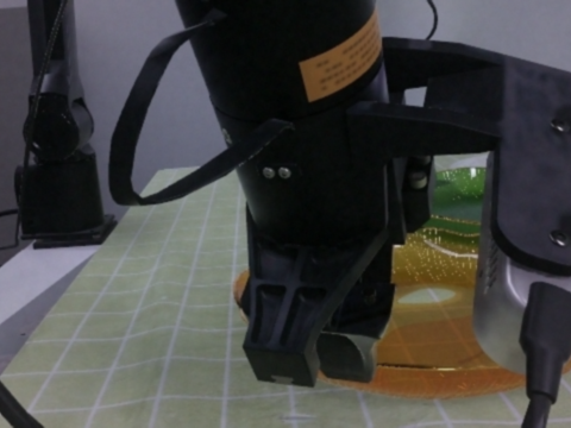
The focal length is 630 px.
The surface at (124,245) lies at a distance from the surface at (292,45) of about 55.7 centimetres.
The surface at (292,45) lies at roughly 16.8 centimetres from the camera.
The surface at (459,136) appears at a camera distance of 17.9 centimetres.
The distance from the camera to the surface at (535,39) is 137.1 centimetres.
